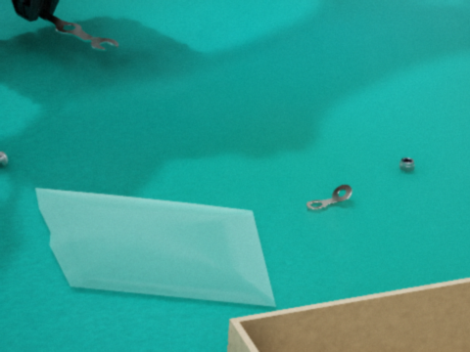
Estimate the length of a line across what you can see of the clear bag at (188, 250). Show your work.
Physical size ≈ 8.9 cm
Opposite edges: (50, 236), (264, 258)
Size in the image = √((264 - 50)² + (258 - 236)²) = 215 px
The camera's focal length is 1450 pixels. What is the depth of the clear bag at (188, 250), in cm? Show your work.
Distance from the camera = focal length · physical size / size in the image = 1450 · 8.9 / 215 = 60.0 cm
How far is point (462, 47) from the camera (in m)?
0.825
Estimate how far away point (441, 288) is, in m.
0.519
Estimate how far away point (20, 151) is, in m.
0.671
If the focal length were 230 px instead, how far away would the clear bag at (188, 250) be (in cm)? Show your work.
Distance from the camera = focal length · physical size / size in the image = 230 · 8.9 / 215 = 9.5 cm
